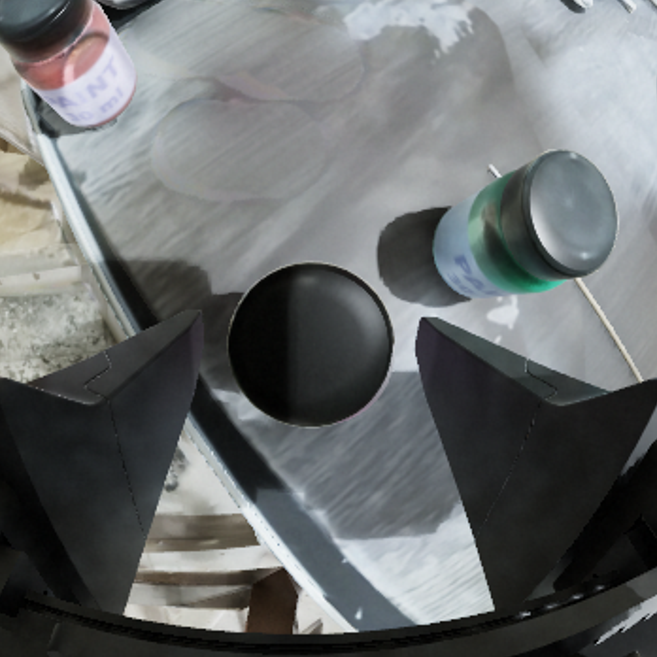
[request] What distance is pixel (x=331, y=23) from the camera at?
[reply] 14 centimetres
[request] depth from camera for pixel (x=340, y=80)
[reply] 14 centimetres
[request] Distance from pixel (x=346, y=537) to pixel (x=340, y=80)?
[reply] 17 centimetres
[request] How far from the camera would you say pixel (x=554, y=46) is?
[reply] 15 centimetres
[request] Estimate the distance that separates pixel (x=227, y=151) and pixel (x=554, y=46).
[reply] 16 centimetres
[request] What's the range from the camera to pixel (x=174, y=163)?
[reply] 14 centimetres
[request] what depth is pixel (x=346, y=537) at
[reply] 15 centimetres
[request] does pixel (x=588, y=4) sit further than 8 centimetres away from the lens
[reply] yes
